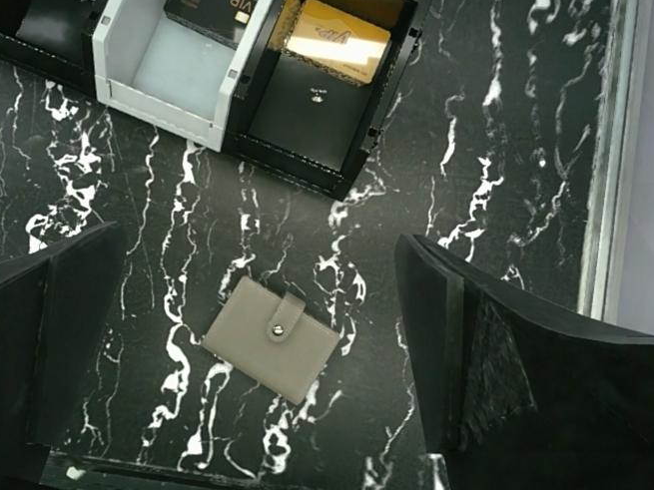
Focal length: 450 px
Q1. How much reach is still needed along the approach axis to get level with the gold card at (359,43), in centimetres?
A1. 29.7

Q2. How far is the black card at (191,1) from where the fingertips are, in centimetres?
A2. 35.3

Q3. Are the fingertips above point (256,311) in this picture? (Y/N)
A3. Y

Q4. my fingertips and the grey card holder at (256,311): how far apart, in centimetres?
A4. 28.1

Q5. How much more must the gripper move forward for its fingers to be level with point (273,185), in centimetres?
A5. 19.6

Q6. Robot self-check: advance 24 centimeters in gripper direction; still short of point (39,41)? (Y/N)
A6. Y

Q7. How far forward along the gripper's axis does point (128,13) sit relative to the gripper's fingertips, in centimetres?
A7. 27.1

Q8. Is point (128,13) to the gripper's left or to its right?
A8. left

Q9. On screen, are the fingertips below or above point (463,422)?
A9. above

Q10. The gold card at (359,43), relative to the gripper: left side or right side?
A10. right

